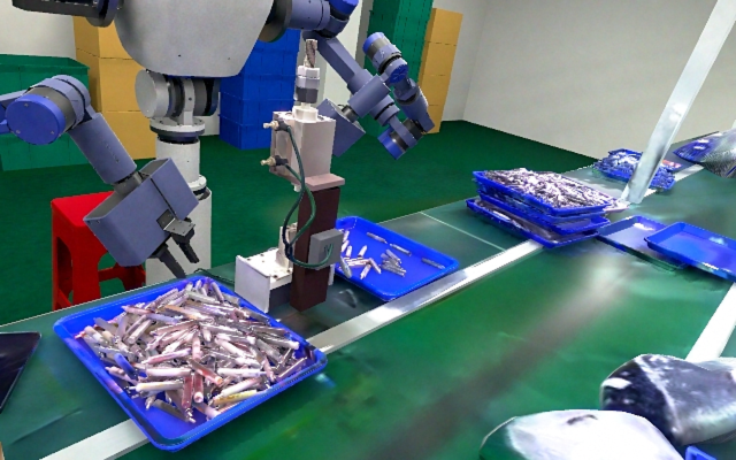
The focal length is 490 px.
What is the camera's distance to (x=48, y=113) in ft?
1.736

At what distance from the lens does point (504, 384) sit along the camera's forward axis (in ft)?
2.621

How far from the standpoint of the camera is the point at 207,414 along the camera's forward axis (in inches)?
24.07

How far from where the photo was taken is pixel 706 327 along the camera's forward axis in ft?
3.502

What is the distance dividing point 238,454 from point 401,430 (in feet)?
0.722

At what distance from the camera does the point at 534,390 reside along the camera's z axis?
2.615ft

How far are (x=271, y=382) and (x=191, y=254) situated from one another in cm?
23.7

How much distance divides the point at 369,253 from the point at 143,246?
0.583 meters

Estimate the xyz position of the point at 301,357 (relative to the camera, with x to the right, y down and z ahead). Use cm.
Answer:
(-10.2, 19.7, 75.4)

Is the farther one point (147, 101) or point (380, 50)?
point (147, 101)

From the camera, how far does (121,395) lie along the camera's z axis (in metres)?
0.613

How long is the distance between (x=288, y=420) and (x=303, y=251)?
0.974 ft

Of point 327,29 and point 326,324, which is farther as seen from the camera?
point 327,29

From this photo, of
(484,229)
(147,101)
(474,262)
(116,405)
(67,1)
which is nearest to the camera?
(116,405)

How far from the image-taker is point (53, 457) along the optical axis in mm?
552

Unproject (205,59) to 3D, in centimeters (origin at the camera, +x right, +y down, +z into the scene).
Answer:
(-34.7, -36.5, 103.8)

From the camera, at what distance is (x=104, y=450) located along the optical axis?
1.869ft
